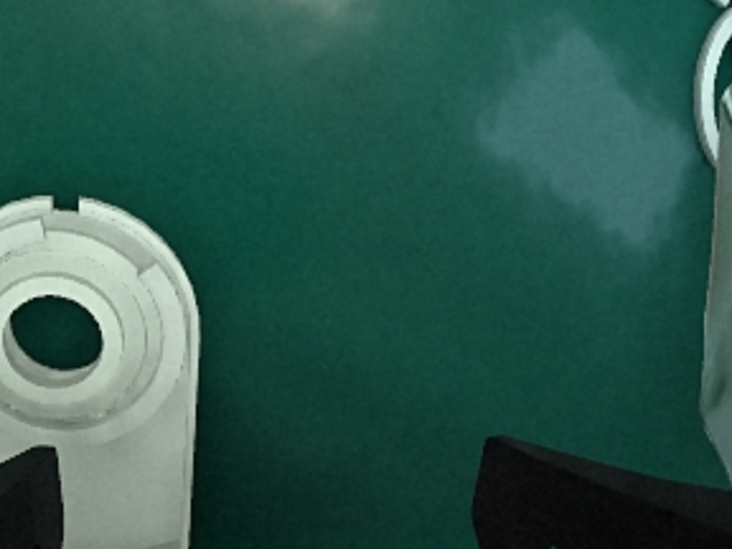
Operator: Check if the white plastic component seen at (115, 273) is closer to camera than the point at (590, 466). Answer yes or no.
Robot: no
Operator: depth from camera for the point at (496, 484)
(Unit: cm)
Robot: 10.0 cm
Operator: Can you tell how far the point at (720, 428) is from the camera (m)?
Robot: 0.184 m
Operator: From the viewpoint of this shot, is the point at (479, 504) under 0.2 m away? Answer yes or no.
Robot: yes
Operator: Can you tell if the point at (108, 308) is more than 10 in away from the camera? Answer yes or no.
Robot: no
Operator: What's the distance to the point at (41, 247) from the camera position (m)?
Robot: 0.129 m
